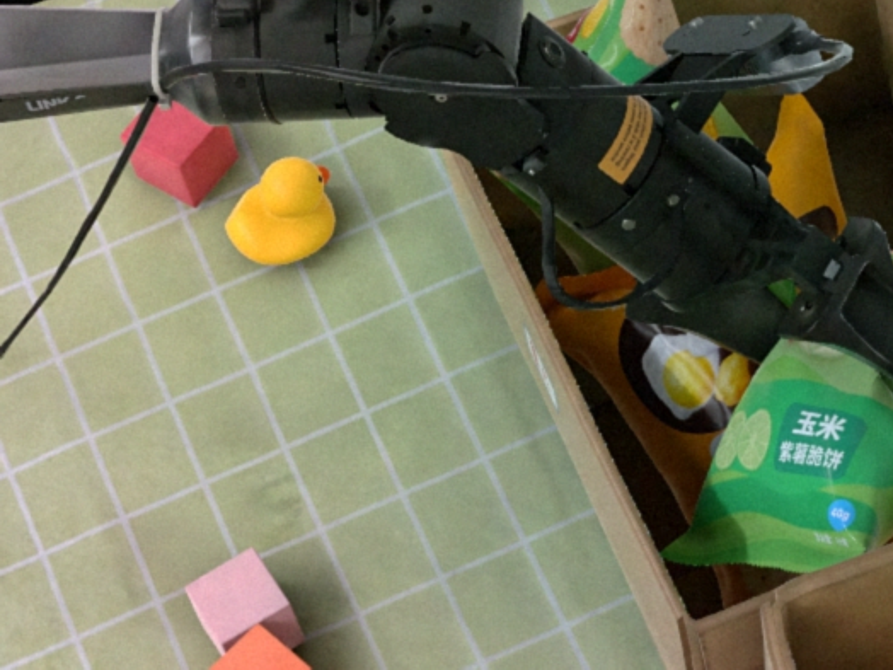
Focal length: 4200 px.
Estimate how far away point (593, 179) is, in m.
1.620
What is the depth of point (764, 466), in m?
1.696
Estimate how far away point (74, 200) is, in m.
1.990
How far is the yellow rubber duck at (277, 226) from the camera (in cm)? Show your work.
Actual size ~ 5.5 cm
Opposite edges: (249, 259), (327, 170)
Apparent size = sqrt((327 - 249)**2 + (259 - 170)**2) = 118 px
Depth = focal length * actual size / apparent size = 4200 * 5.5 / 118 = 195.8 cm
